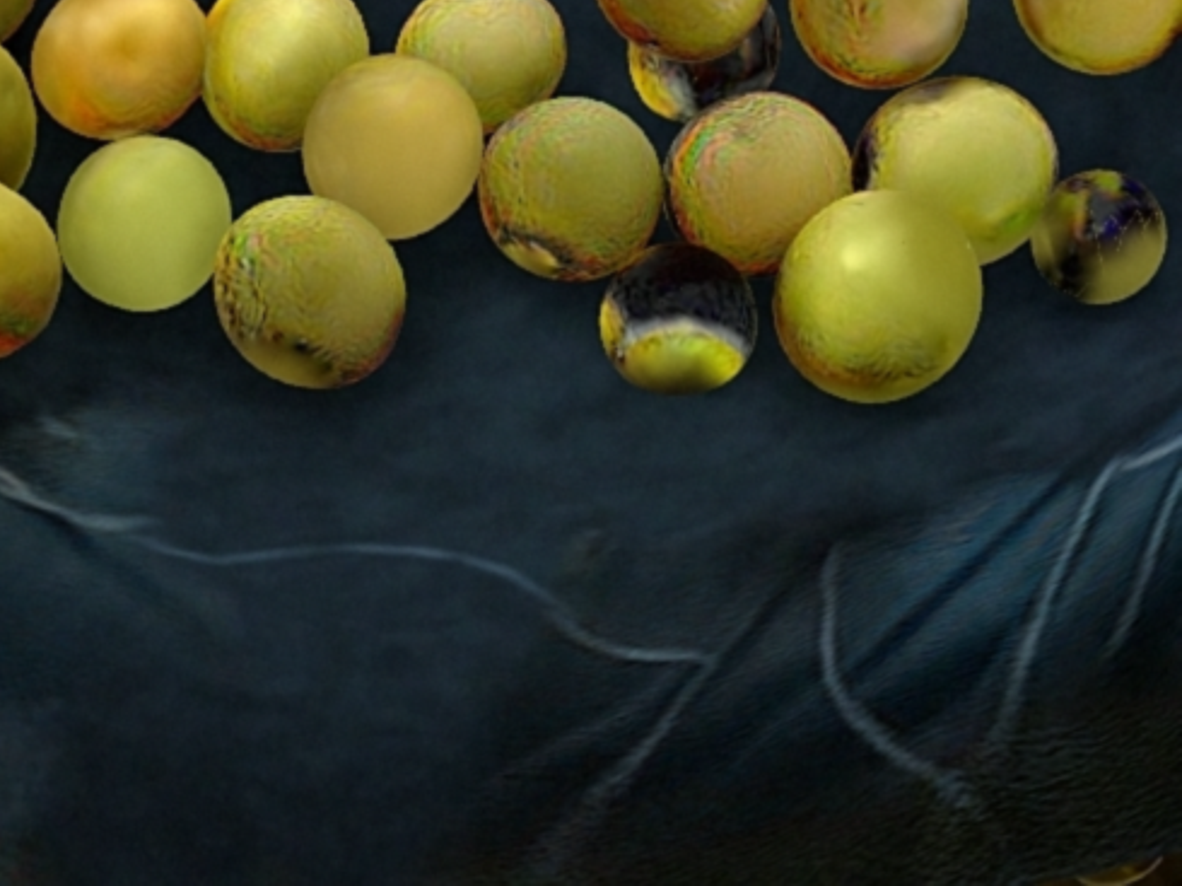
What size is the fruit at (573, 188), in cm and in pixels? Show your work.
True span ≈ 3.3 cm
Endpoints: (477, 188), (663, 188)
Apparent span = 663 - 477 = 186 px
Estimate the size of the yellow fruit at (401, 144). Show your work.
True span ≈ 3.2 cm
Endpoints: (319, 94), (472, 189)
Apparent span = √((472 - 319)² + (189 - 94)²) = 180 px
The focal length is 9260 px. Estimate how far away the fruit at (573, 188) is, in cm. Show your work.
Depth = focal length · true span / apparent span = 9260 · 3.3 / 186 = 164.3 cm
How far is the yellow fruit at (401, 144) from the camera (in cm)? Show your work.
Depth = focal length · true span / apparent span = 9260 · 3.2 / 180 = 164.6 cm
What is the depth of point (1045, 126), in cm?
166.9
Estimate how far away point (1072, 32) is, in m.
1.667
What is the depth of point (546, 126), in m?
1.661
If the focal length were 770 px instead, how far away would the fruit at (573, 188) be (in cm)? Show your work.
Depth = focal length · true span / apparent span = 770 · 3.3 / 186 = 13.7 cm
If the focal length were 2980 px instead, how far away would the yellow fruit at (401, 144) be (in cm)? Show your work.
Depth = focal length · true span / apparent span = 2980 · 3.2 / 180 = 53.0 cm
